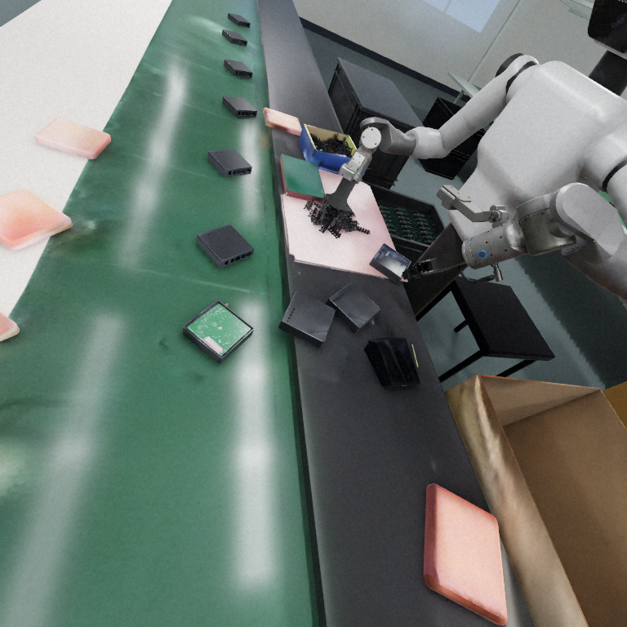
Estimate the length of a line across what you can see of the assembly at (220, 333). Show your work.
True size ≈ 11.6 cm
Edges: (197, 314), (238, 347)
Size in the image = √((238 − 197)² + (347 − 314)²) = 53 px
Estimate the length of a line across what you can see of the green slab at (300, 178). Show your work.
True size ≈ 15.0 cm
Edges: (281, 174), (322, 184)
Size in the image = √((322 − 281)² + (184 − 174)²) = 42 px
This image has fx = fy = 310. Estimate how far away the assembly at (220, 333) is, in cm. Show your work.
Distance from the camera = focal length × true size ÷ size in the image = 310 × 11.6 ÷ 53 = 67.8 cm
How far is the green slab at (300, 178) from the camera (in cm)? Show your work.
Distance from the camera = focal length × true size ÷ size in the image = 310 × 15.0 ÷ 42 = 110.7 cm
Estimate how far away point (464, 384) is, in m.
0.771
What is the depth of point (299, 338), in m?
0.729
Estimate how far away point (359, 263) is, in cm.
97.8
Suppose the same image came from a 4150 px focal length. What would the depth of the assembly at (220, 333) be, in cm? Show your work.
Distance from the camera = focal length × true size ÷ size in the image = 4150 × 11.6 ÷ 53 = 908.3 cm
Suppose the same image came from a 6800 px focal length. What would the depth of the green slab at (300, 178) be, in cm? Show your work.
Distance from the camera = focal length × true size ÷ size in the image = 6800 × 15.0 ÷ 42 = 2428.6 cm
